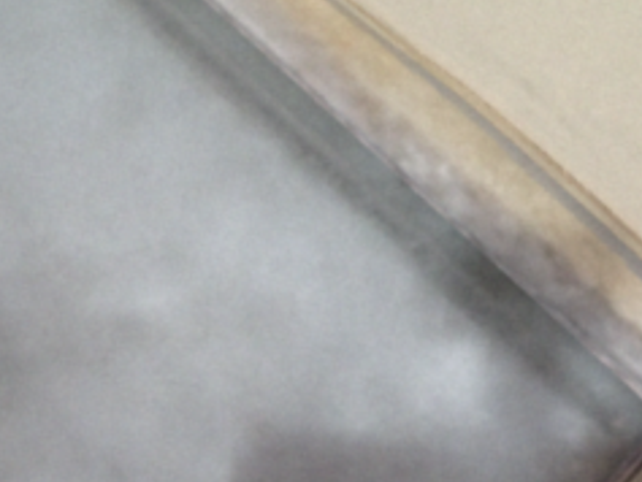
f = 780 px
Please give distance of the spot at 537,125 from the long cream slab @ 518,136.
Answer:
Around 1.0 cm
At what distance from the camera does the long cream slab @ 518,136 appear?
Answer:
Around 26.7 cm
Quick one: depth of the spot at 537,125?
Answer:
Around 25.8 cm
Report the point-to-point distance between the spot at 350,31 and the spot at 375,77.
Answer:
Around 1.9 cm
What's the spatial distance between the spot at 488,60 and the spot at 304,50?
Answer:
Around 5.9 cm
